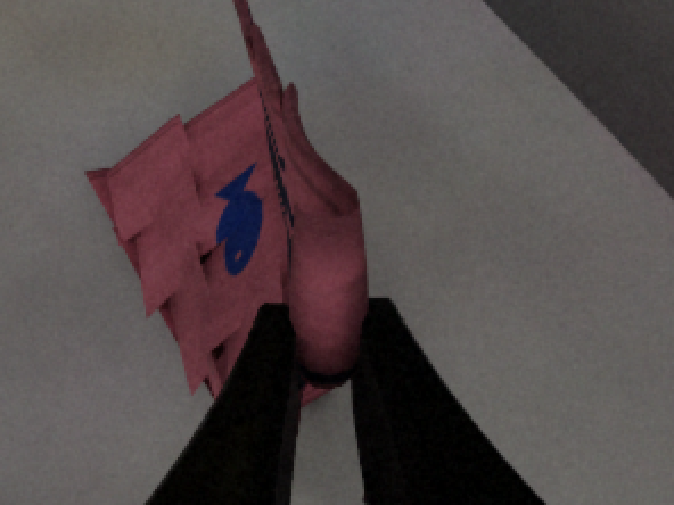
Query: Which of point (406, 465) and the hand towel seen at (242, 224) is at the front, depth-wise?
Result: Point (406, 465)
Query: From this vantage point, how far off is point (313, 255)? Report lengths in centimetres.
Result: 7.0 centimetres
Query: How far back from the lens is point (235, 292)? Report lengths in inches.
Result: 8.9 inches
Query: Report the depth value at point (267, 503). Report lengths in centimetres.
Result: 4.5 centimetres
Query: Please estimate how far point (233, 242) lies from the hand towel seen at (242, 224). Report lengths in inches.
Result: 0.5 inches
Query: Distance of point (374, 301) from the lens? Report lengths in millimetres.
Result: 81 millimetres
